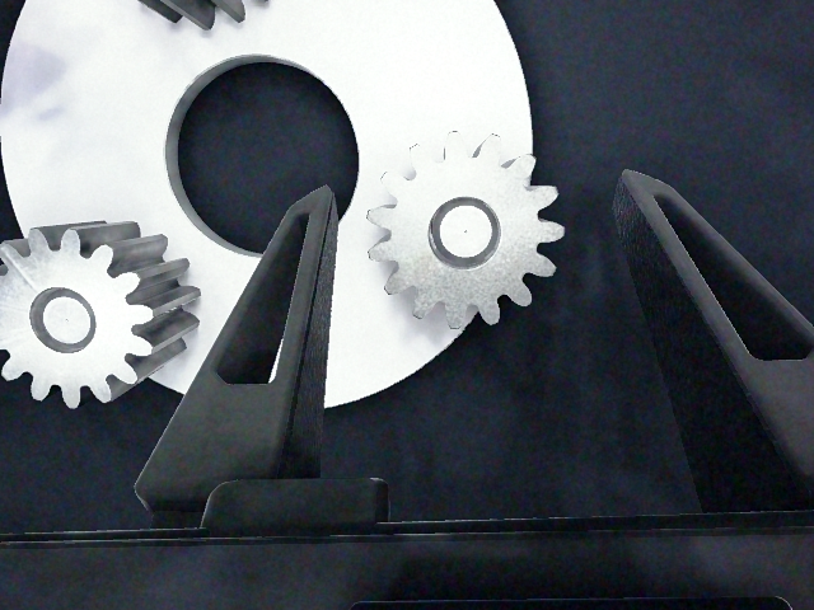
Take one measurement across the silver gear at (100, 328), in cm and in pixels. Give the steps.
Real size ≈ 4.1 cm
Edge pixels: (100, 221), (100, 400)
Apparent size = 400 - 221 = 179 px
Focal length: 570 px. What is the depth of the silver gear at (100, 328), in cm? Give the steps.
Distance from the camera = focal length · real size / apparent size = 570 · 4.1 / 179 = 13.1 cm
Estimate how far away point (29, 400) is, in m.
0.169
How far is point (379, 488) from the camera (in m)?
0.055
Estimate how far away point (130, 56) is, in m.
0.140
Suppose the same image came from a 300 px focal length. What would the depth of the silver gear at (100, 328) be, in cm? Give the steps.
Distance from the camera = focal length · real size / apparent size = 300 · 4.1 / 179 = 6.9 cm
